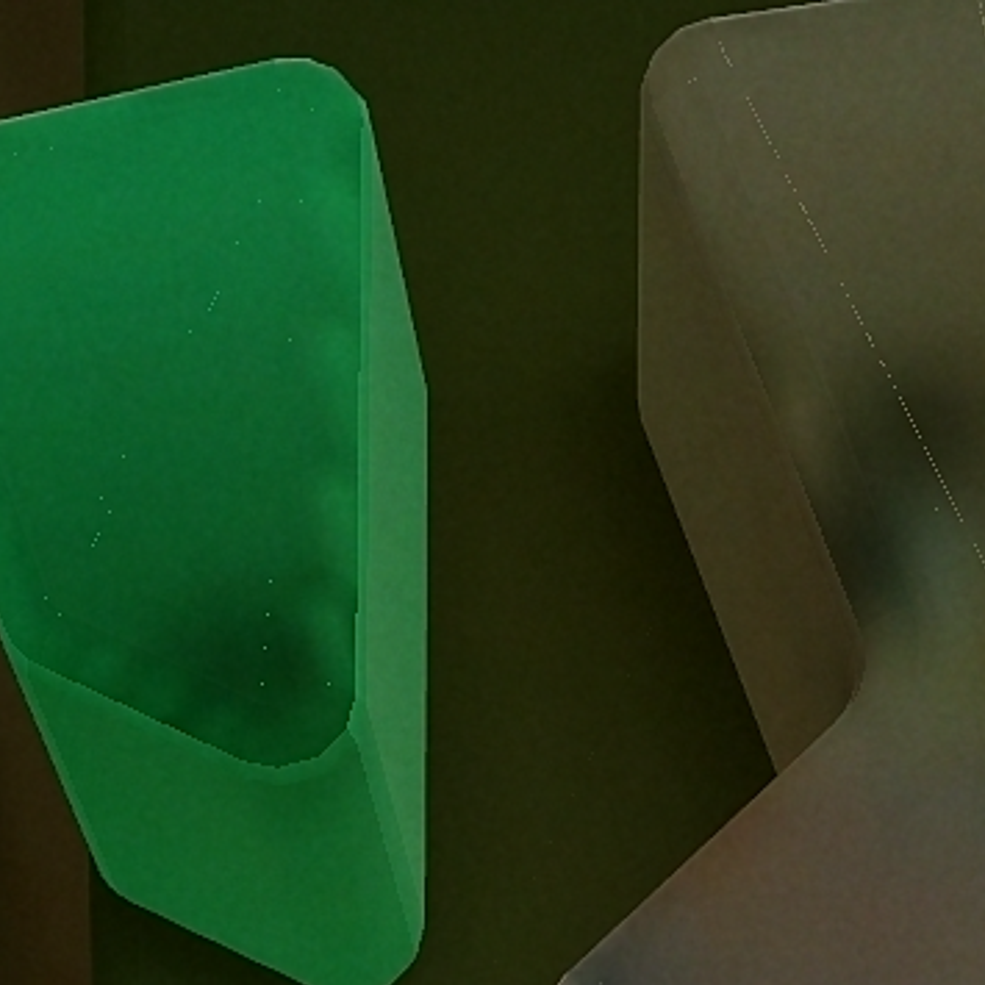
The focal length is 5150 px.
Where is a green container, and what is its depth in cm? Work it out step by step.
Location: (151, 403)
Edge pixels: (96, 100), (291, 978)
Size in pixels = √((291 − 96)² + (978 − 100)²) = 899 px
True size ≈ 6.0 cm
Distance from the camera = focal length × true size ÷ size in pixels = 5150 × 6.0 ÷ 899 = 34.4 cm
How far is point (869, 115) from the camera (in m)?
0.319
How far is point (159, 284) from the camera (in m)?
0.320
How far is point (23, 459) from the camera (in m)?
0.315
